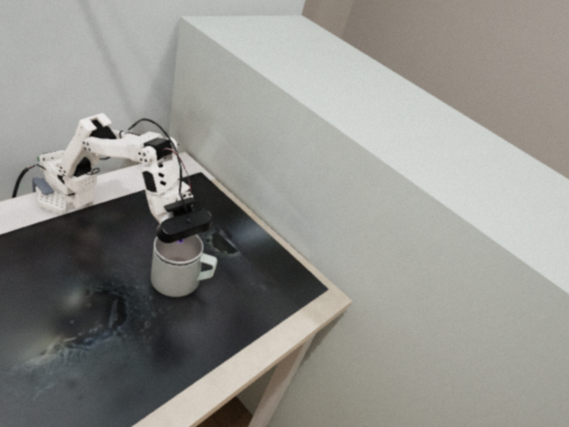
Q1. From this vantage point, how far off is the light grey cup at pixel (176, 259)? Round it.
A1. 3 ft

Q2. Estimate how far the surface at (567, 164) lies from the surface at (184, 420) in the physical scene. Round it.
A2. 6 ft

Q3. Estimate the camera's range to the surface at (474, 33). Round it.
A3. 7 ft

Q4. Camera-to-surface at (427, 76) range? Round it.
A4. 7 ft

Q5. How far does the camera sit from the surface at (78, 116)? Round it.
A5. 3 ft

